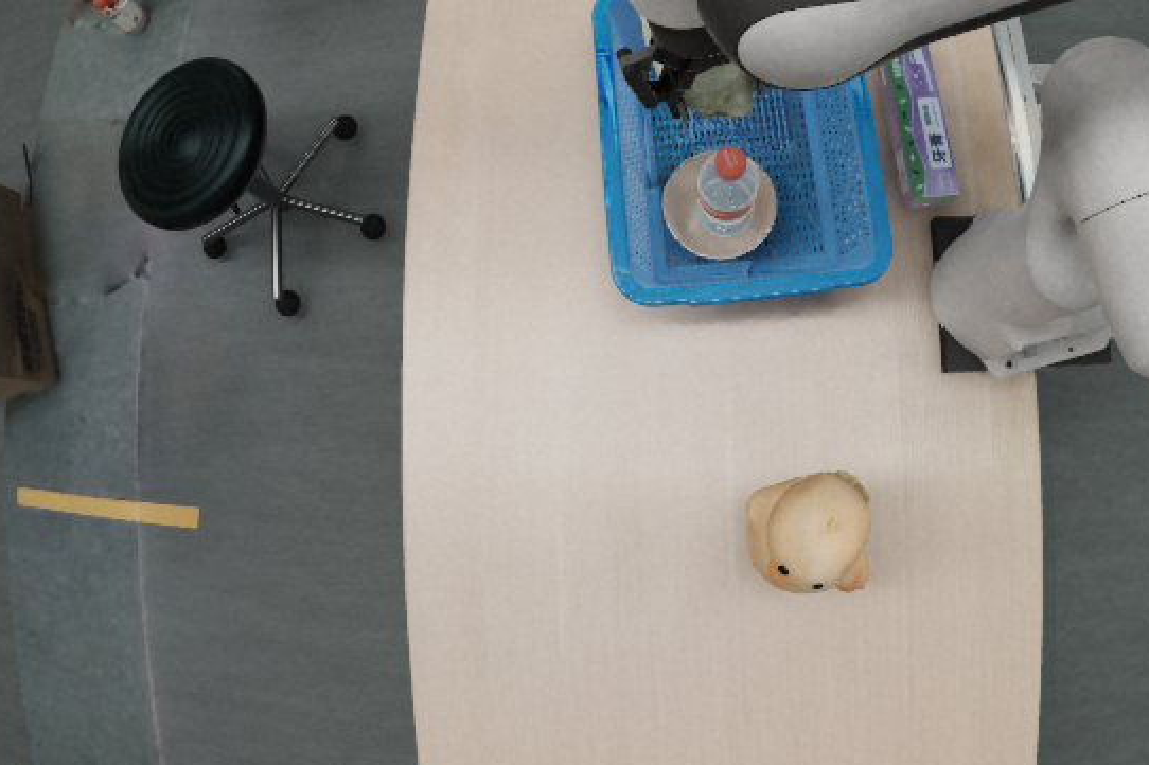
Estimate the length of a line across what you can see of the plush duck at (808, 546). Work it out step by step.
Real span ≈ 10.0 cm
Edges: (808, 474), (808, 592)
Apparent span = 592 - 474 = 118 px
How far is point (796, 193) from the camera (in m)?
0.877
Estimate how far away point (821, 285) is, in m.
0.754
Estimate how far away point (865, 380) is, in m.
0.844
